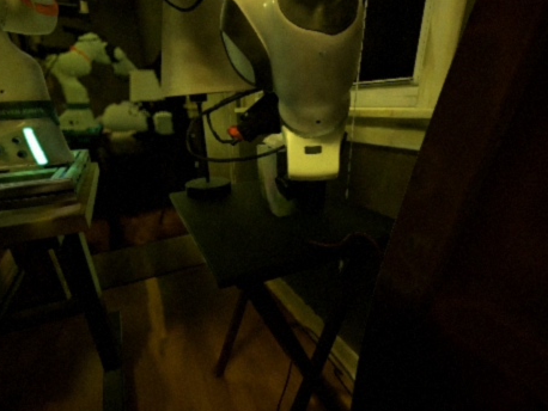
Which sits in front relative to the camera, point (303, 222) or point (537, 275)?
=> Point (537, 275)
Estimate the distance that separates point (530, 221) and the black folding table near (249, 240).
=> Approx. 352 mm
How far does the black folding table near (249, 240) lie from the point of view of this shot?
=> Approx. 490 mm
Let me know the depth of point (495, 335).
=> Approx. 237 mm
